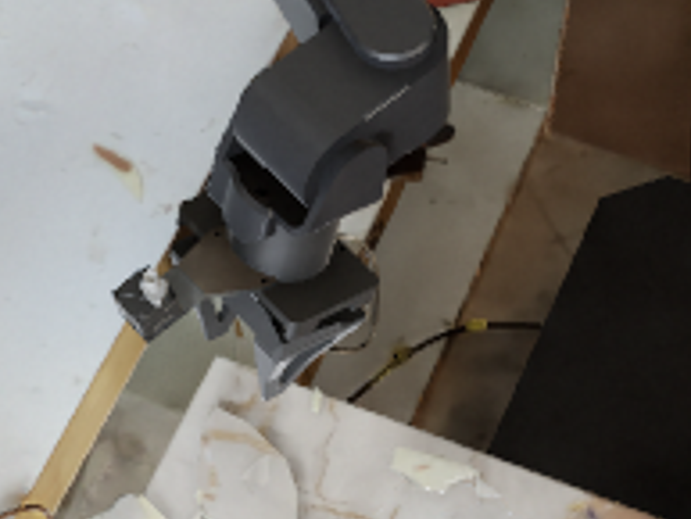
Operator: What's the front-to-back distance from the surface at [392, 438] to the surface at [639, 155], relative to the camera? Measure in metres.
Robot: approx. 1.30 m
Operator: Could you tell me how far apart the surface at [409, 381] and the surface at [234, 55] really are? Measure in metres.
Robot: approx. 1.11 m
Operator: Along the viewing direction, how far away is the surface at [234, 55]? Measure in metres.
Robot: approx. 1.14 m
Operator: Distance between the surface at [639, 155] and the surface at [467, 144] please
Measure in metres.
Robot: approx. 0.24 m
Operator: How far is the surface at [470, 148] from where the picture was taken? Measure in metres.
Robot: approx. 2.40 m
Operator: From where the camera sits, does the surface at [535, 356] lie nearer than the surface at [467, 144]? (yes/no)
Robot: yes
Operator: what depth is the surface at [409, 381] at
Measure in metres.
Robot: approx. 2.20 m
